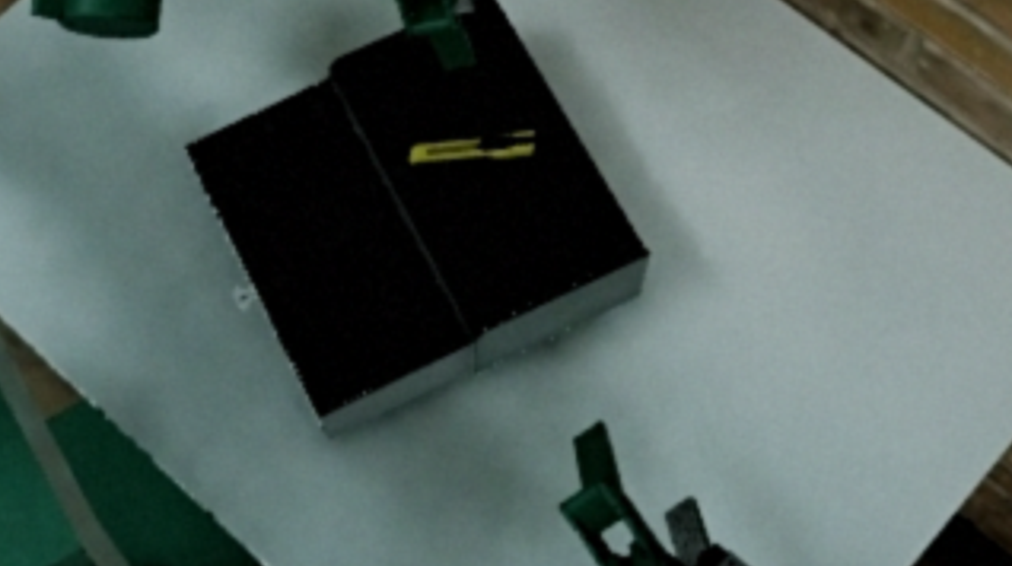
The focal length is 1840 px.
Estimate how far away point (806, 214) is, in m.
1.41
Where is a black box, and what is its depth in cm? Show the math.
Position in the image: (501, 271)
Edges: (238, 302), (575, 133)
Size in pixels = sqrt((575 - 238)**2 + (302 - 133)**2) = 377 px
Real size ~ 27.8 cm
Depth = focal length * real size / size in pixels = 1840 * 27.8 / 377 = 135.7 cm
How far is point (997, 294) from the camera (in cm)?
137.4
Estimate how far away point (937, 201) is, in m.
1.41
